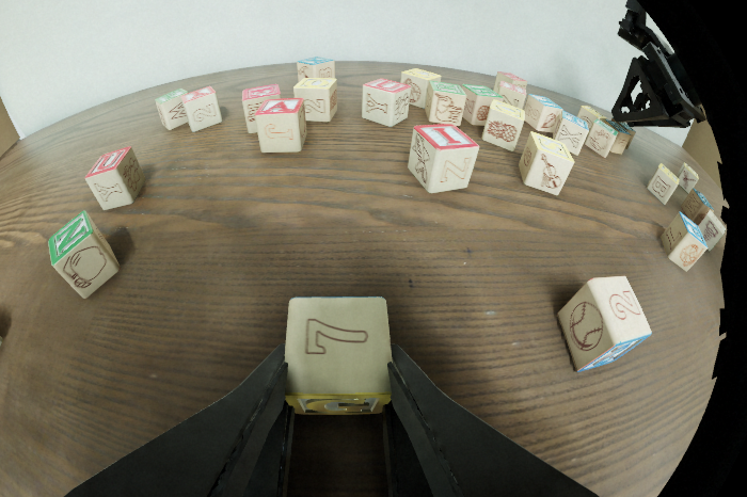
- does the gripper need to shift right to line up with the letter block seen at (679, 246)
A) No
B) Yes
- B) Yes
- How much more forward travel do the fingers need to be level with the letter block seen at (679, 246)?
A) 2 cm
B) 1 cm
C) 5 cm
- C) 5 cm
- Based on the wrist camera, what up or down move of the end effector aligns it with the letter block seen at (679, 246)?
A) up: 3 cm
B) down: 3 cm
- A) up: 3 cm
